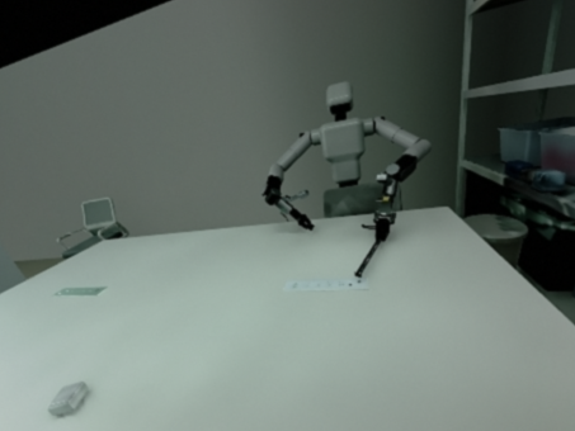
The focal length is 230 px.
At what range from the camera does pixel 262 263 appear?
3.502ft

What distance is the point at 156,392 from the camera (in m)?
0.605

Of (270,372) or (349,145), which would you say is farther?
(349,145)

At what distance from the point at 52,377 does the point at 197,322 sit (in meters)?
0.412

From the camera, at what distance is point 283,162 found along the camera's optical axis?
1.459 m

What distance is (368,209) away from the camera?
1.334 meters

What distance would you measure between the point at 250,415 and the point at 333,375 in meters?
0.194

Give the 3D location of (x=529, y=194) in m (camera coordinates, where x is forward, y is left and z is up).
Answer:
(1.229, -1.361, 0.118)

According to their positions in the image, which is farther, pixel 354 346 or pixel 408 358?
pixel 354 346

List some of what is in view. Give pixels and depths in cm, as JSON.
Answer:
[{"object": "white power strip", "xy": [326, 284], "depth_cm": 82.4}, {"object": "small grey block", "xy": [66, 405], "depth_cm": 60.2}]

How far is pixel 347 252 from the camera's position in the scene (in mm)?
990

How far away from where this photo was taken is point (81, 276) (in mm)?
1351

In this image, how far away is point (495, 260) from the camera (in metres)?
0.748

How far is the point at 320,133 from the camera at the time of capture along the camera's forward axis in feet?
4.669

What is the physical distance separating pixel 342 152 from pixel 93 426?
144.5 cm

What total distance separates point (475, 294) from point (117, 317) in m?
1.230

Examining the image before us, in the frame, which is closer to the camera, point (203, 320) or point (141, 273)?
point (203, 320)

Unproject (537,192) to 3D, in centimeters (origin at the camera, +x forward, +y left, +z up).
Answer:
(117.3, -134.2, 12.7)
